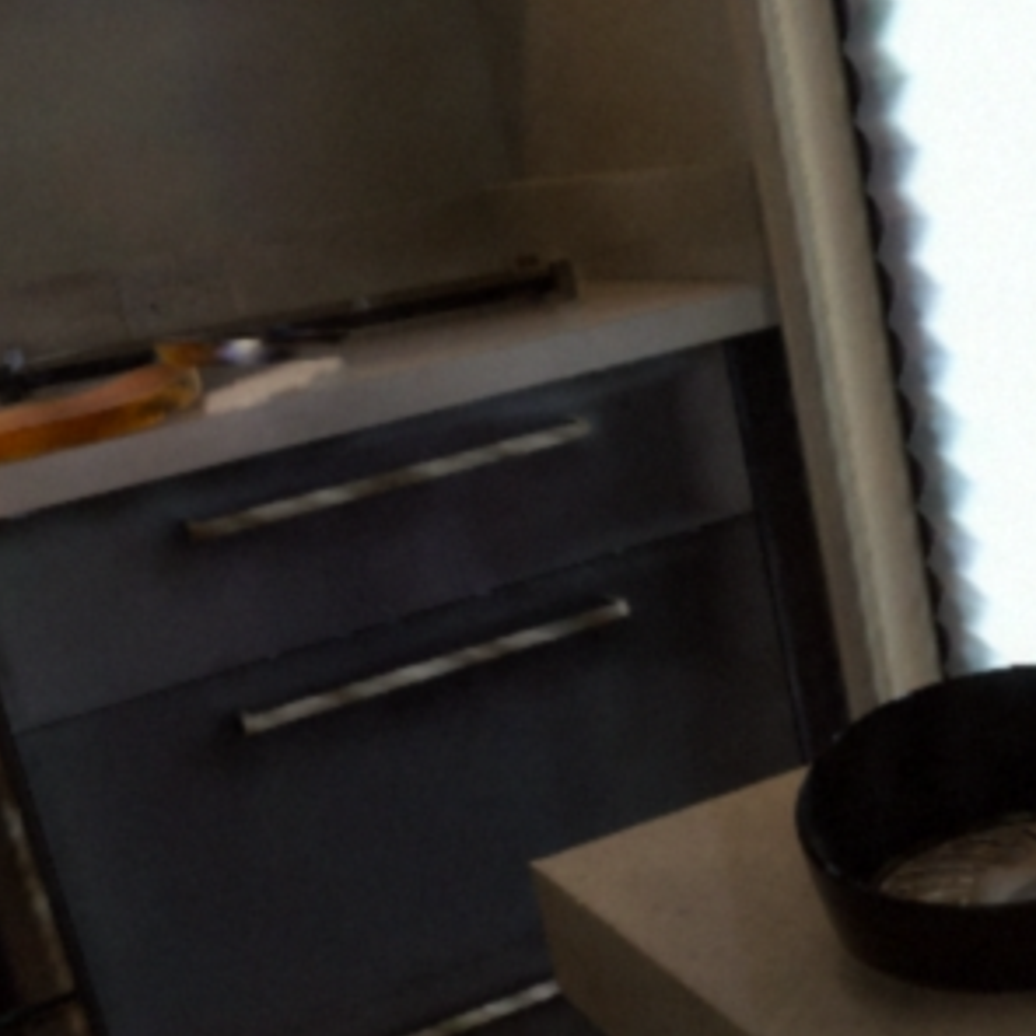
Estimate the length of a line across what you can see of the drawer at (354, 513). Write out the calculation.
True span ≈ 15.7 cm
Edges: (332, 434), (386, 622)
Apparent span = √((386 - 332)² + (622 - 434)²) = 196 px
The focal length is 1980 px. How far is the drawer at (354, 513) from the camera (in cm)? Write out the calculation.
Distance = focal length · true span / apparent span = 1980 · 15.7 / 196 = 158.6 cm
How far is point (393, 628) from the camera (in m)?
1.609
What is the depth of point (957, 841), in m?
0.431
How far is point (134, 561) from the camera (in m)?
1.500
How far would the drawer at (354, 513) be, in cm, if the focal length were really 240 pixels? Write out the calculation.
Distance = focal length · true span / apparent span = 240 · 15.7 / 196 = 19.2 cm
